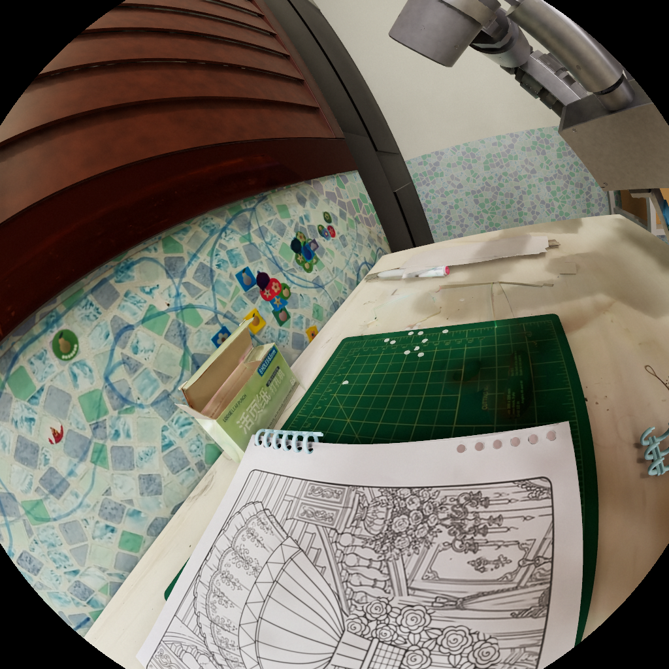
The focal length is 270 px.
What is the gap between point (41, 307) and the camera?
11.0cm

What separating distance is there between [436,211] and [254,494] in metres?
1.464

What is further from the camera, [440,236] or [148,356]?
[440,236]

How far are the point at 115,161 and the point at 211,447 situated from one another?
276mm

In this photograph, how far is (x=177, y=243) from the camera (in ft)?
0.695

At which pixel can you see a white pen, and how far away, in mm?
[440,272], 329 mm

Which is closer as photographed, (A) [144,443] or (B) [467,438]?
(B) [467,438]

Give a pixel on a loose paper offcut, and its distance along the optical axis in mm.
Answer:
(496, 247), 328 mm

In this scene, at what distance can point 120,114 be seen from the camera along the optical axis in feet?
0.467

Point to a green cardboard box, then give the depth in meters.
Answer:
(219, 404), 0.210 meters

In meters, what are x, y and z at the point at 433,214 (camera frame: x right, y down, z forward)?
(0.525, -0.635, 1.280)

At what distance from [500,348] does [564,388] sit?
0.208 ft

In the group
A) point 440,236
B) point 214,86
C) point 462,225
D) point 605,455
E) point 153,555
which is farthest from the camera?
point 440,236

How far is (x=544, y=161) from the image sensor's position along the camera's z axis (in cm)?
82.4

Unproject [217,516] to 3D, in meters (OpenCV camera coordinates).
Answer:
(-0.081, 0.126, 0.147)

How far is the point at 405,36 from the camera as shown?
96 millimetres

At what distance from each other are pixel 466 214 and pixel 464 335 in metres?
1.293

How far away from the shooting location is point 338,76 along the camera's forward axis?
60.2 cm

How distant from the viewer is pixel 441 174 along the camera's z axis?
1.129 meters

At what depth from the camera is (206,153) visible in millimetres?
225
